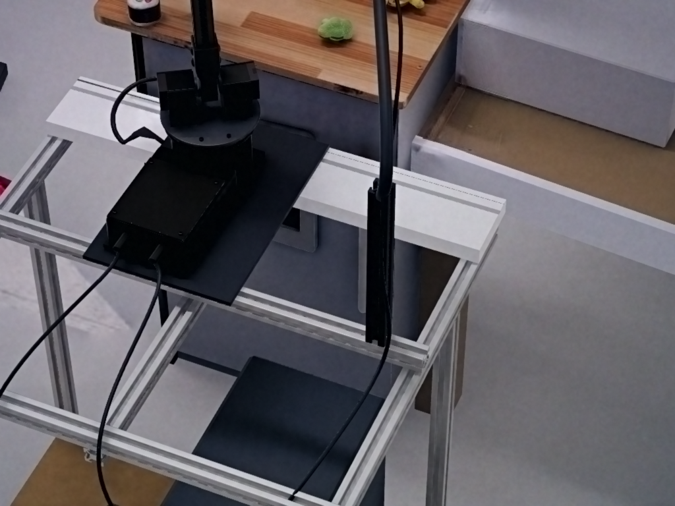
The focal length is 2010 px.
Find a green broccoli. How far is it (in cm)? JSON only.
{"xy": [329, 28], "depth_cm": 226.9}
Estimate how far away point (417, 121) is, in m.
2.342
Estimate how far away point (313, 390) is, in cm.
212.4
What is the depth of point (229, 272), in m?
2.012
